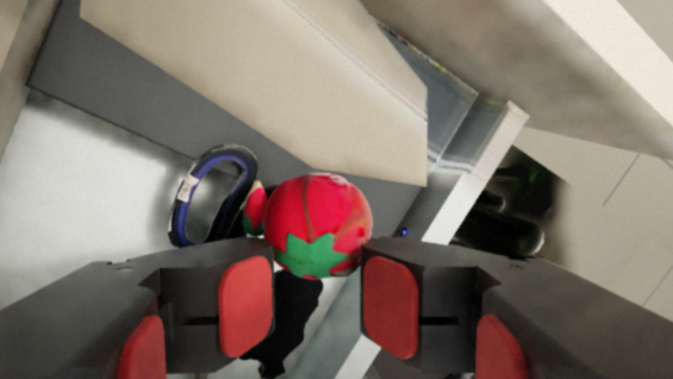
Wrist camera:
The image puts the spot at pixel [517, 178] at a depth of 107.4 cm.
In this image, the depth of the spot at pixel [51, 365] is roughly 7.1 cm.
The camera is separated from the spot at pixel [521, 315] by 9.6 cm.
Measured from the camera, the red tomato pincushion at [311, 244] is 16.6 cm away.
